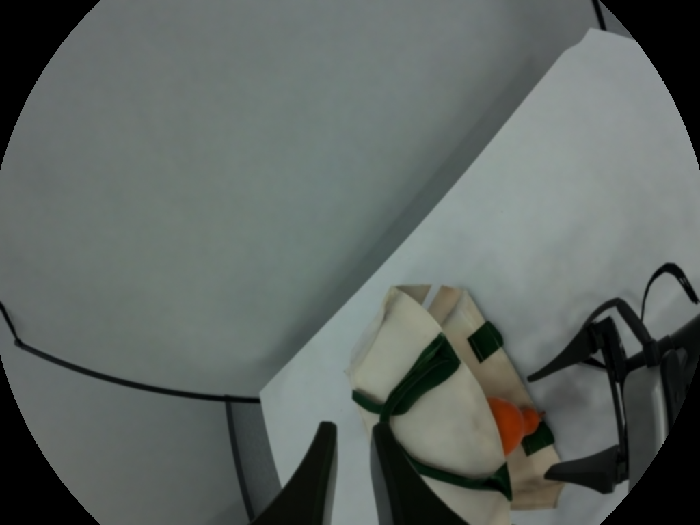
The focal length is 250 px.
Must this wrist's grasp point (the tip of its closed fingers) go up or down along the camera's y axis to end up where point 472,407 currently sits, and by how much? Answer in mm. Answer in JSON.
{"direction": "down", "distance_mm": 70}

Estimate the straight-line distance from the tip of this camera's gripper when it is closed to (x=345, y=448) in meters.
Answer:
0.438

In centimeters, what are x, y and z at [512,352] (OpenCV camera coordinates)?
(20.7, 11.5, 25.7)

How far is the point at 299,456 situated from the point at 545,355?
0.591 metres

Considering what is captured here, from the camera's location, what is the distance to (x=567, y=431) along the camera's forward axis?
16.2 cm

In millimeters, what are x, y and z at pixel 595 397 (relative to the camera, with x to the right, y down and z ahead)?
(278, 153, 153)

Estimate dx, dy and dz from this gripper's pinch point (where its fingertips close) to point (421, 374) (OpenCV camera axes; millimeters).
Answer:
(72, 46, 150)

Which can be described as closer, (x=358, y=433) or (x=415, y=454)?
(x=415, y=454)

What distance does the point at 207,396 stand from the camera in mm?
870

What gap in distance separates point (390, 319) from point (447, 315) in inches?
4.40

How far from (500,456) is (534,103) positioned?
1.690 ft

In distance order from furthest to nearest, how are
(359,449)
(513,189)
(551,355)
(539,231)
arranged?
(359,449) > (513,189) > (539,231) > (551,355)

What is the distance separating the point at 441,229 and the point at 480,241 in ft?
0.251

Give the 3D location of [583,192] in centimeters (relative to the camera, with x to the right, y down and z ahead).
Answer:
(31.5, -9.4, 22.2)

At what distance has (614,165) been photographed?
0.182 m

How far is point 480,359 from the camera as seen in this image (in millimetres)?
273

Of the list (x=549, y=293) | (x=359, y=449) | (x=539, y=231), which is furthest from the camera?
(x=359, y=449)

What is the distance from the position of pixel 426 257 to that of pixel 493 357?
200mm

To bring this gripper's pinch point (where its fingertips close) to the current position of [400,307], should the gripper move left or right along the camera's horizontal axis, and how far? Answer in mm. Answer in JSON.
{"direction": "right", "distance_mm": 52}

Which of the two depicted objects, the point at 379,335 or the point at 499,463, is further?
the point at 379,335

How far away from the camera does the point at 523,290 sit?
0.886 feet

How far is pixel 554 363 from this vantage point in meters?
0.145

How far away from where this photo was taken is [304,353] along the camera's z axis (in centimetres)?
59.6

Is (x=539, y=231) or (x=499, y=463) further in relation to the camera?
(x=539, y=231)

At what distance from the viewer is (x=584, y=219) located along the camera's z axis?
21.8 cm

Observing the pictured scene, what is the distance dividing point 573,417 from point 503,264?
0.746 ft

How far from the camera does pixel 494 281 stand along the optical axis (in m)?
0.306
